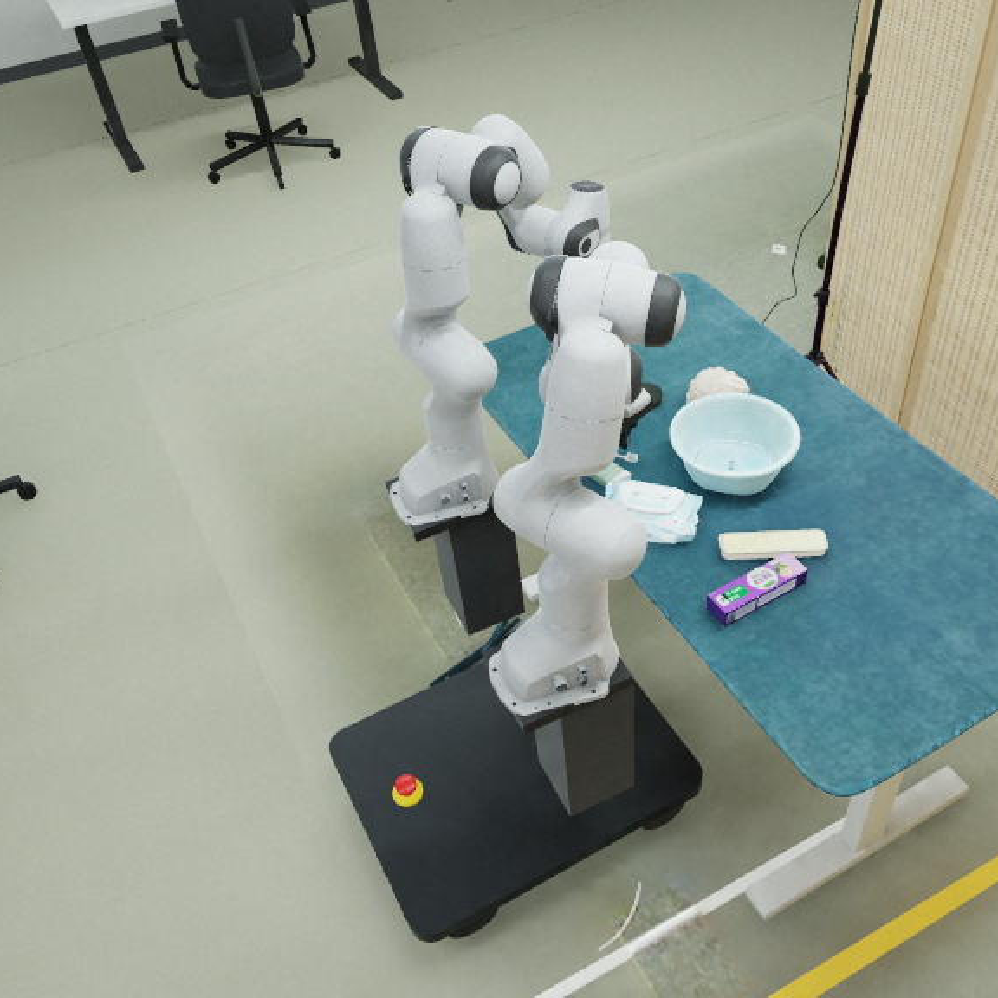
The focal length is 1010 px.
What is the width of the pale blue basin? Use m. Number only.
0.25
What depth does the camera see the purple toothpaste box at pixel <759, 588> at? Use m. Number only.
1.79
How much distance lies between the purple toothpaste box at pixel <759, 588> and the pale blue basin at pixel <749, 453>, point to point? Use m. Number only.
0.40
